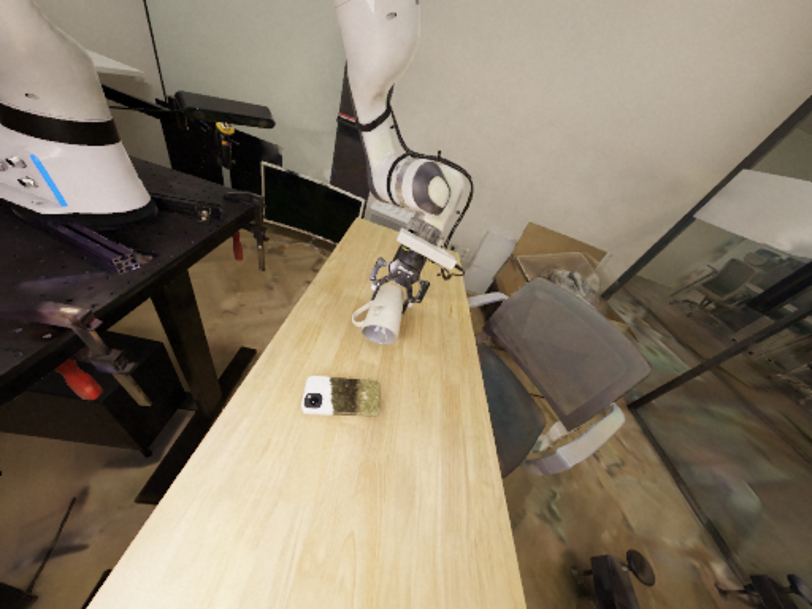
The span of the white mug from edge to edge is 13.4 cm.
